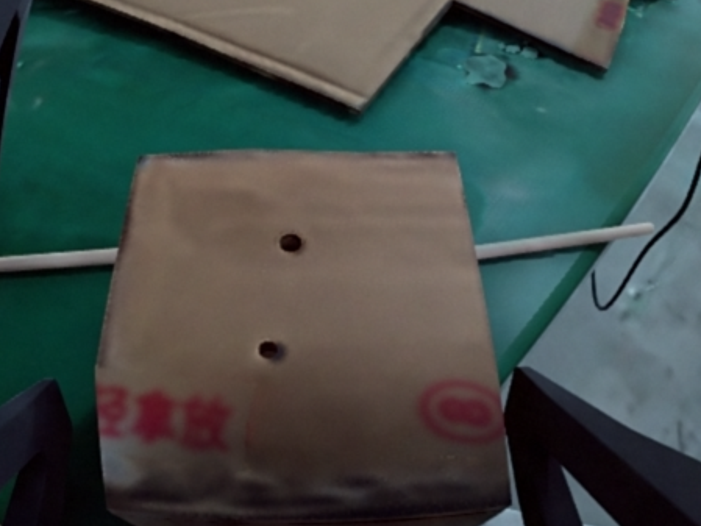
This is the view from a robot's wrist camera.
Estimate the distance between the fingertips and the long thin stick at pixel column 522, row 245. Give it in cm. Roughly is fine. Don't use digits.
Twelve centimetres.

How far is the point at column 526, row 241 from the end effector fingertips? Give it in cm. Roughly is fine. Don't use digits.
Twelve centimetres.

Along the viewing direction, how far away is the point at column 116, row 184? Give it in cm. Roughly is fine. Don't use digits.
Twenty-three centimetres.

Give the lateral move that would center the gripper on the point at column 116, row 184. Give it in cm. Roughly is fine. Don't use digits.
Six centimetres left.

